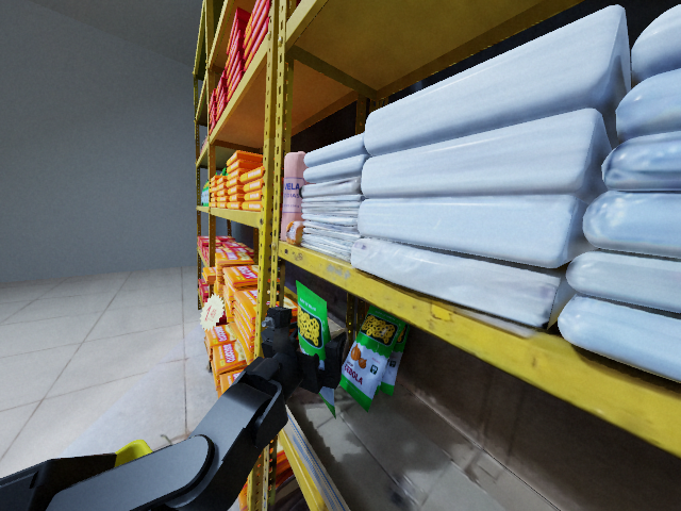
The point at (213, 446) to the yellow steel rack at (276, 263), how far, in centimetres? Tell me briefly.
That's roughly 26.5 cm.
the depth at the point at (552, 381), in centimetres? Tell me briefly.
It's 11.6 cm away.
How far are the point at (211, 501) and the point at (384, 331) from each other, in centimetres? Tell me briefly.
It's about 38.9 cm.
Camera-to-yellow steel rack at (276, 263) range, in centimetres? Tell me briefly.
The yellow steel rack at (276, 263) sits about 42.1 cm away.
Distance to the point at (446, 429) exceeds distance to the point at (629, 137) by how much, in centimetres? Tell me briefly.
Roughly 35.1 cm.
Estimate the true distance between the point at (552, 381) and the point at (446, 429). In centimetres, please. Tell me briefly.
Somewhere around 45.3 cm.
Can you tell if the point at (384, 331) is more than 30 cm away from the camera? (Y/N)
Y
